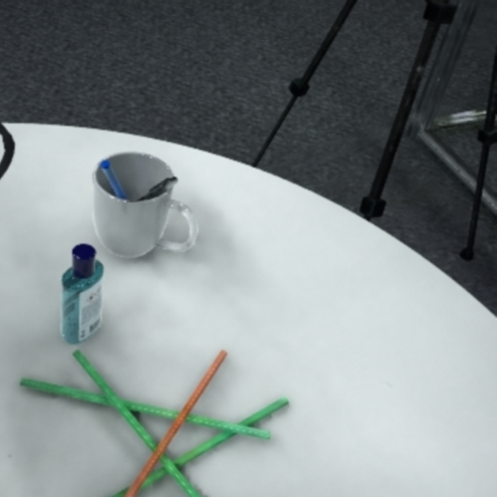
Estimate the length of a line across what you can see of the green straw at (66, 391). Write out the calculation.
Actual size ~ 9.0 cm
Edges: (20, 381), (109, 401)
Size in the image = sqrt((109 - 20)**2 + (401 - 381)**2) = 91 px
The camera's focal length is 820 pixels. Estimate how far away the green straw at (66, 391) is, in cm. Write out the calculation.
Depth = focal length * actual size / size in the image = 820 * 9.0 / 91 = 81.1 cm
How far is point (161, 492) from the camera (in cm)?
73.8
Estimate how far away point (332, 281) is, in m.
0.955
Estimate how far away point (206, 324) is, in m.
0.889
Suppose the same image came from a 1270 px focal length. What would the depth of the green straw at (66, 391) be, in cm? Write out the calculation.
Depth = focal length * actual size / size in the image = 1270 * 9.0 / 91 = 125.6 cm
